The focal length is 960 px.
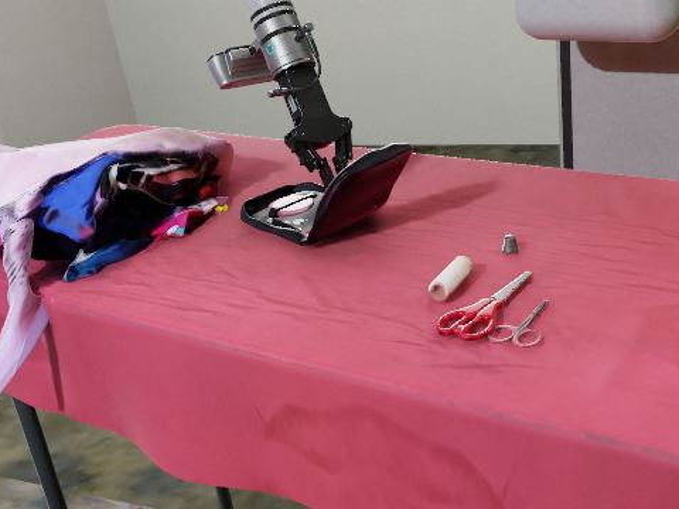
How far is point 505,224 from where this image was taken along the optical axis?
109.6 centimetres

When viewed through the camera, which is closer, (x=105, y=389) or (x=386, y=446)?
(x=386, y=446)

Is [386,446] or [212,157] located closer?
[386,446]

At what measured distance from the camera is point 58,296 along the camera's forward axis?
1079 millimetres

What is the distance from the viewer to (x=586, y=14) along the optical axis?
1122 millimetres

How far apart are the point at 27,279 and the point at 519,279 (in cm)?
54.3

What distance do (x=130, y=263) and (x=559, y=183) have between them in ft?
1.736

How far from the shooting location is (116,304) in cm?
104.1

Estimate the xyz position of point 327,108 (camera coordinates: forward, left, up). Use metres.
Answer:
(1.179, 0.015, 0.180)

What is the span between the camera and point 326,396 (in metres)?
0.883

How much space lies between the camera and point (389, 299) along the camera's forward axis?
3.188 feet

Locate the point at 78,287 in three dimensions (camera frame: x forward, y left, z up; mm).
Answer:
(1092, 294, -37)

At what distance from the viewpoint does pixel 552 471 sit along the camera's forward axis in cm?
76.4

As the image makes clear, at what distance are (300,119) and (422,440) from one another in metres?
0.484

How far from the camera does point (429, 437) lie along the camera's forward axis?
83.3cm

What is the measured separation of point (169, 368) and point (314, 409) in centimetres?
18.3
